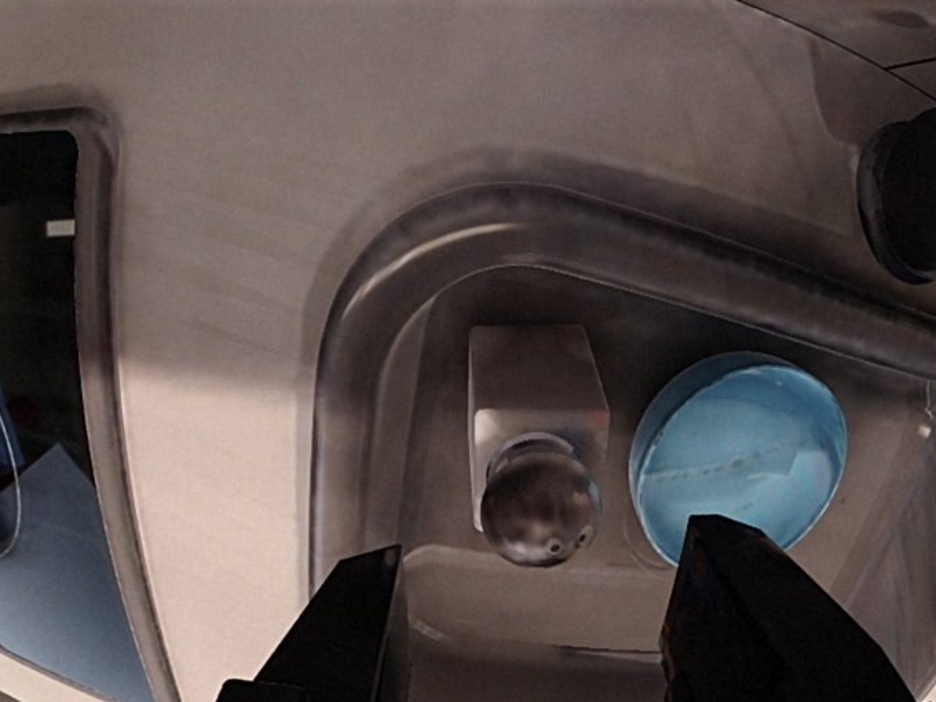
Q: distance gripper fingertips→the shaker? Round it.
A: 0.03 m
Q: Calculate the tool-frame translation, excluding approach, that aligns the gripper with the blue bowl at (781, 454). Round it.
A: right 0.11 m, then down 0.02 m
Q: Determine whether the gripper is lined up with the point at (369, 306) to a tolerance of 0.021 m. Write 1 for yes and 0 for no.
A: 0
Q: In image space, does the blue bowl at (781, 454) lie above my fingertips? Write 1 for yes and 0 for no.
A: 1
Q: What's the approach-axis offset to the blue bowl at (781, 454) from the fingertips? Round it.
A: 0.10 m
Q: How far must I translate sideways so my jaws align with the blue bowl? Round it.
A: right 0.11 m
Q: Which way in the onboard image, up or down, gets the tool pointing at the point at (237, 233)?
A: up
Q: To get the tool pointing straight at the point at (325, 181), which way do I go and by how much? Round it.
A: left 0.04 m, then up 0.07 m
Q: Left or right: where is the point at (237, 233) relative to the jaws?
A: left
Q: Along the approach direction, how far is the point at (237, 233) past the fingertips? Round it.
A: 0.05 m
